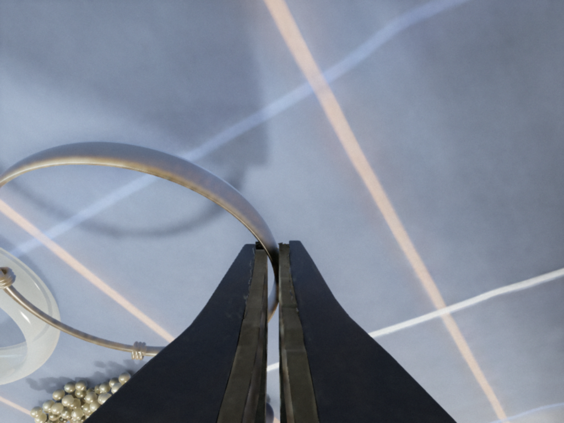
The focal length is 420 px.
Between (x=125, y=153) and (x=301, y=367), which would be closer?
(x=301, y=367)

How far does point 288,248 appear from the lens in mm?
90

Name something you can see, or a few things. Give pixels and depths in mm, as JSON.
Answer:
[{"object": "thin metal bangle", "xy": [179, 169], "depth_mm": 79}]

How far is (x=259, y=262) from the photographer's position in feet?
0.282

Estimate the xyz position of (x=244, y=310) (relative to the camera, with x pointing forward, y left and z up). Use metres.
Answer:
(0.067, 0.006, -0.016)

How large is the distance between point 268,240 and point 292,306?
2.5cm

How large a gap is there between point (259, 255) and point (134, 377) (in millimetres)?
43

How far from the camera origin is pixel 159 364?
0.053 metres

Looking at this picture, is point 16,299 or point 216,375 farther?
point 16,299

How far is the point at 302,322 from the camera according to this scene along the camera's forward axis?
0.061m

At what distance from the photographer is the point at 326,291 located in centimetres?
7.1

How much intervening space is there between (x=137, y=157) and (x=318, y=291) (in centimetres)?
4.0

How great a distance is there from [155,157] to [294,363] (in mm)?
47

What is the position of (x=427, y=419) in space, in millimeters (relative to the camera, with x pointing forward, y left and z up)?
(43, -15, -21)

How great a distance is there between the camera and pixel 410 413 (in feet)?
0.145

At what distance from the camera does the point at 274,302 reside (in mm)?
100

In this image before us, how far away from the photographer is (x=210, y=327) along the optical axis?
6.1cm

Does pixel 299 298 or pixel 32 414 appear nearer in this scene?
pixel 299 298
